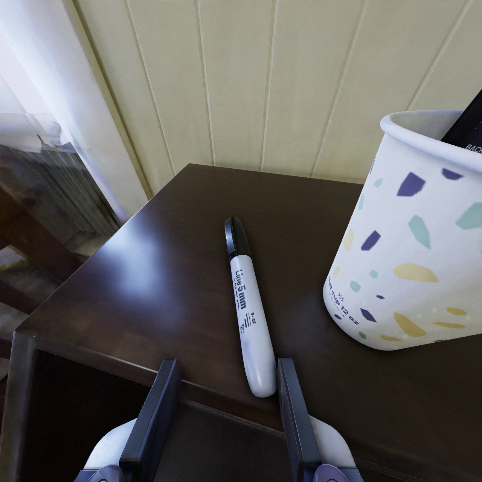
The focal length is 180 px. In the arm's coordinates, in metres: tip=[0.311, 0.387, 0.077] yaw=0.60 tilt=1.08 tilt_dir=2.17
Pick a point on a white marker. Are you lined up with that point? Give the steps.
White marker: pixel (251, 310)
Where the gripper would land, going straight down: (229, 366)
Error right in the image ≈ 0.013 m
Error up in the image ≈ 0.026 m
Image right, in the arm's axes = (cos(yaw), sin(yaw)) = (cos(0.60), sin(0.60)) = (0.825, 0.565)
Image up, in the arm's axes = (-sin(yaw), cos(yaw)) = (-0.565, 0.825)
Move = error right × image right + error up × image up = 0.013 × (0.825, 0.565) + 0.026 × (-0.565, 0.825) = (-0.004, 0.029) m
Target = tip + move = (0.311, 0.387) + (-0.004, 0.029) = (0.307, 0.416) m
Distance to move = √((-0.004)² + 0.029²) = 0.029 m
Lined up (within 0.02 m)? 0.029 ≥ 0.02, so no
